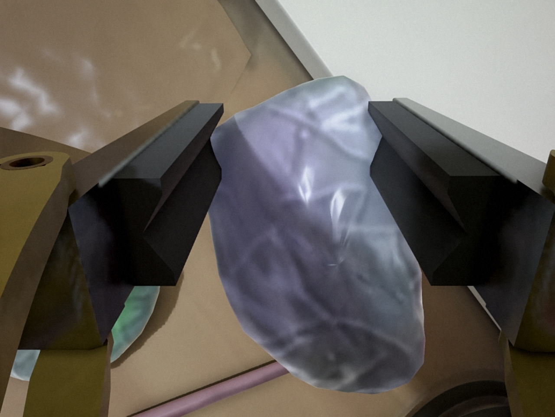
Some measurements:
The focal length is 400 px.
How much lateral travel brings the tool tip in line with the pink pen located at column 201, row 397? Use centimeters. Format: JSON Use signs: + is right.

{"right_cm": -4.2}

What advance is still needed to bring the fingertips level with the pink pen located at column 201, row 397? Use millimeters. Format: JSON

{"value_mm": 8}

